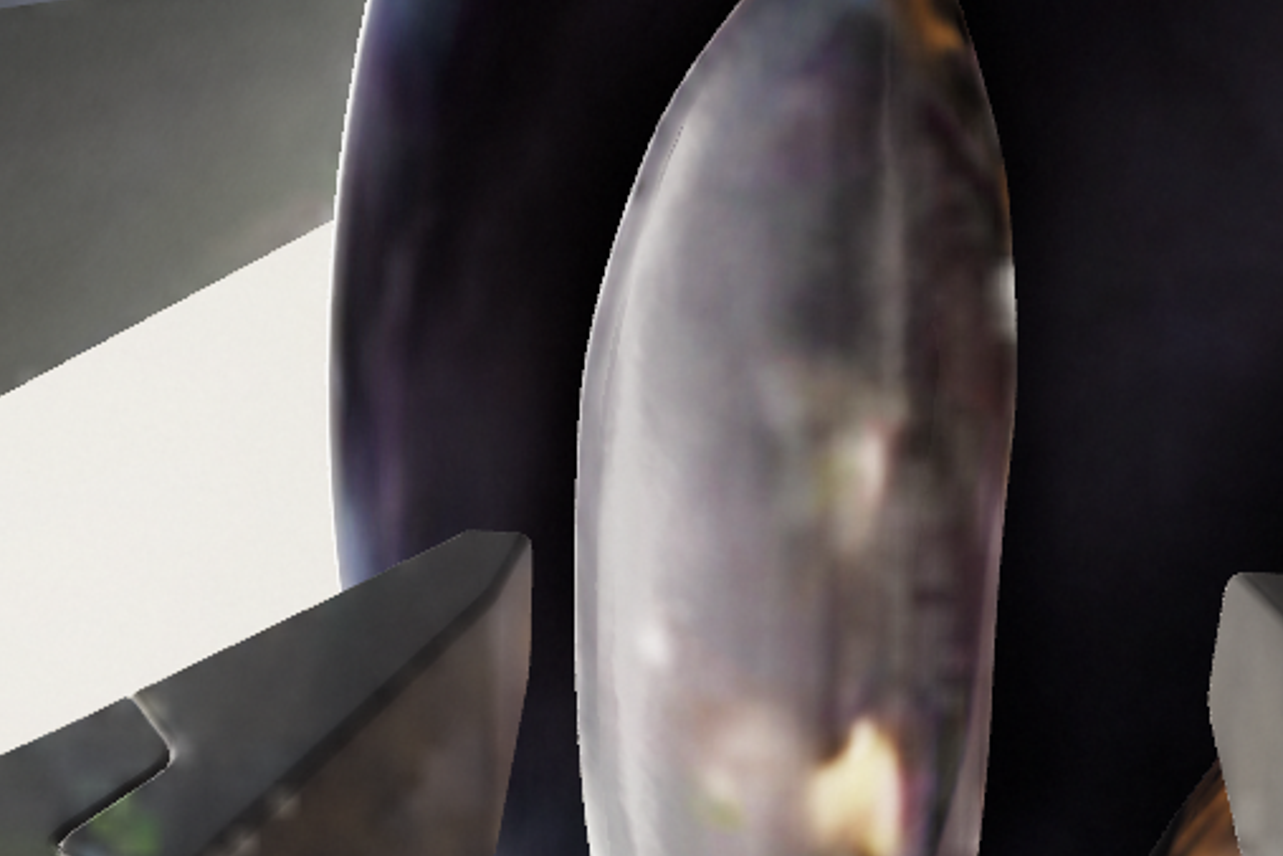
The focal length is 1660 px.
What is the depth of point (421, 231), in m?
0.12
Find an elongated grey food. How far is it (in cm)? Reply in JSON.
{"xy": [851, 667], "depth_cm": 11.9}
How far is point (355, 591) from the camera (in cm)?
9.0
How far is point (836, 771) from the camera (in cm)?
12.1
